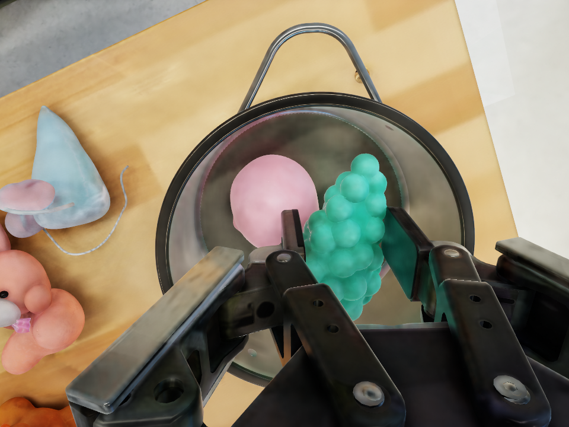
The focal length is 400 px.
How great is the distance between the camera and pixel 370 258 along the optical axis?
0.530 feet

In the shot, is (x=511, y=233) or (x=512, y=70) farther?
(x=512, y=70)

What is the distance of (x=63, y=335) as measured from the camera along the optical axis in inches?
7.50

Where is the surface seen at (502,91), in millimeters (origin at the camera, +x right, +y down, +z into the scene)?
(419, -234, 778)

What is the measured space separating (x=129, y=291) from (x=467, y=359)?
19.5cm

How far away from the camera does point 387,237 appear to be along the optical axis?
16.4cm

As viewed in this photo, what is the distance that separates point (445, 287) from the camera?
102 mm

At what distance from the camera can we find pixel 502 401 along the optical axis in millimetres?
70

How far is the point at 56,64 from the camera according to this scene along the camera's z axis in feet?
2.35

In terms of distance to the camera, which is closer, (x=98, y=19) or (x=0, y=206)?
(x=0, y=206)

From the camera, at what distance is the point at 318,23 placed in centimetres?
14.2

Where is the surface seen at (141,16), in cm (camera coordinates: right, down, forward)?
(-25.4, -34.8, 70.2)

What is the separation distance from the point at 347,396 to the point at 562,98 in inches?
36.53

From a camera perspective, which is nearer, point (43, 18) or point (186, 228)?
point (186, 228)

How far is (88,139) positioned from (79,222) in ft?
0.15

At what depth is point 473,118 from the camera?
0.701 ft

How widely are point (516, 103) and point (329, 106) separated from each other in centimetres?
79.2
